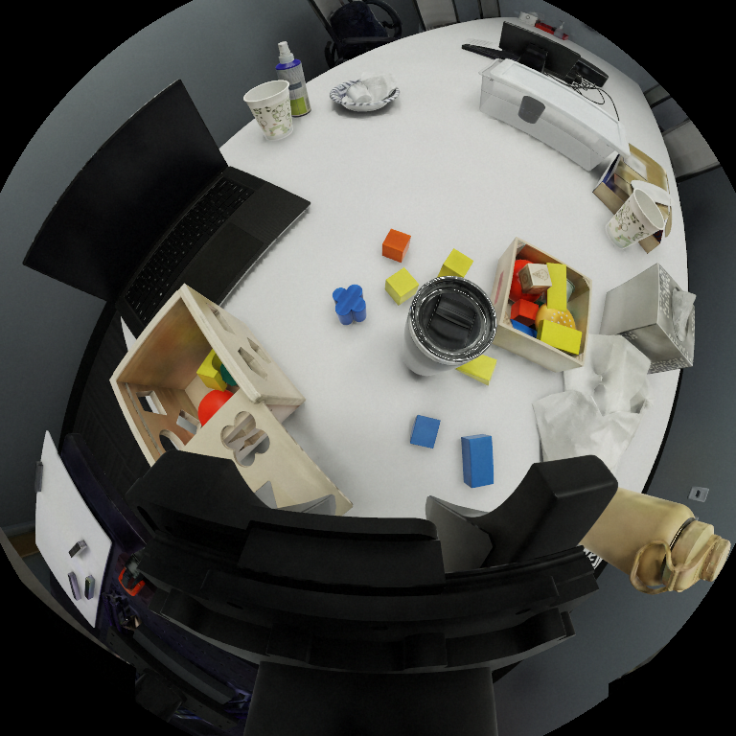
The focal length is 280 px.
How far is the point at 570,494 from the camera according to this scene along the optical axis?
0.039m

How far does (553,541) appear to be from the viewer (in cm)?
4.5

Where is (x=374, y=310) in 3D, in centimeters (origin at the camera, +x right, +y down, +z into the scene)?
(0.8, -7.5, 35.6)

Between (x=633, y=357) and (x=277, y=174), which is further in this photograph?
(x=277, y=174)

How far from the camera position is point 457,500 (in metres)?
0.319

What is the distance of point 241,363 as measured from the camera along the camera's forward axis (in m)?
0.218

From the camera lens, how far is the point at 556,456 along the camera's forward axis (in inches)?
11.58

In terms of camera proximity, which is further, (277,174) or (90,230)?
(277,174)

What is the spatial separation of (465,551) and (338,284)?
1.124ft

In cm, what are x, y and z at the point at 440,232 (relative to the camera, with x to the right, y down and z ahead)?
(10.6, -19.9, 37.0)

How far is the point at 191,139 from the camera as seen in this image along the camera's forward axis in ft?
0.931

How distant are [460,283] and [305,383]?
223mm

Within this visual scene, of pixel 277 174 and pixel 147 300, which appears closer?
pixel 147 300

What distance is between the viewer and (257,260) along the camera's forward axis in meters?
0.362

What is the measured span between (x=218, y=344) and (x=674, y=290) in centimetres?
55.9

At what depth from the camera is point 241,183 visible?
0.382 m

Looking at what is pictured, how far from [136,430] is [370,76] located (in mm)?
776
